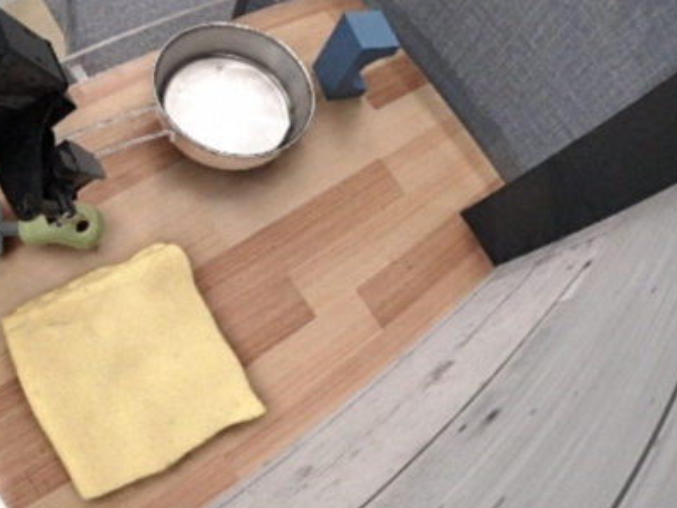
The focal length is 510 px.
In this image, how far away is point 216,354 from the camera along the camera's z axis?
0.253 m

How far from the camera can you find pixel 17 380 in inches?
8.47

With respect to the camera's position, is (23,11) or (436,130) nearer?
(436,130)

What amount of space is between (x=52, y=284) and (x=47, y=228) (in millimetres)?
32

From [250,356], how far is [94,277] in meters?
0.094

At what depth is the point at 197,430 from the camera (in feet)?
0.785

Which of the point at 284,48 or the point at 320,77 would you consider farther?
the point at 320,77

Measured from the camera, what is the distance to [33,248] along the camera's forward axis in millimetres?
236

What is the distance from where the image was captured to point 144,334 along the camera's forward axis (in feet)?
0.792

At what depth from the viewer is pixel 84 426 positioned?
0.708ft

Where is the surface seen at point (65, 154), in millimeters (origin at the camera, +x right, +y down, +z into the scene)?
(-109, -40, 179)

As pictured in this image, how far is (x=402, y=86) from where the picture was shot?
14.67 inches

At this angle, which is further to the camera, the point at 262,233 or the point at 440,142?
the point at 440,142

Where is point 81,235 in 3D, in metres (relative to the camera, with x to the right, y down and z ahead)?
(-0.130, -0.009, 0.232)

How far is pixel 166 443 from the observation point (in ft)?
0.758

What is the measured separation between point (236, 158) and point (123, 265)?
0.084m

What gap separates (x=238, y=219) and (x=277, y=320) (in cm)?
6.3

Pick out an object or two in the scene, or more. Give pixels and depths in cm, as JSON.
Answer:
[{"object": "silver metal pan", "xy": [209, 82], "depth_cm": 30.5}, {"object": "blue arch block", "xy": [351, 50], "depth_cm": 29.6}, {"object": "yellow cloth", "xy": [115, 356], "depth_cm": 23.1}]
